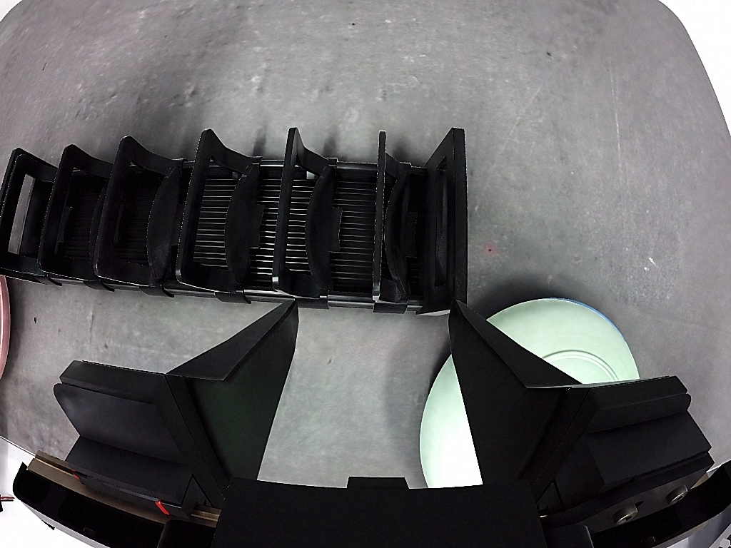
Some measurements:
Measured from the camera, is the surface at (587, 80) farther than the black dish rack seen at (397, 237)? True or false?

True

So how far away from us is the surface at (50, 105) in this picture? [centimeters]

29.9 cm

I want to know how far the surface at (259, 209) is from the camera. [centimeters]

26.9 cm

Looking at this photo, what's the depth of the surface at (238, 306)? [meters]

0.271 m

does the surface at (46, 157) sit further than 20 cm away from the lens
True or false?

True

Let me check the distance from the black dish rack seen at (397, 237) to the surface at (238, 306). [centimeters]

13.4 cm

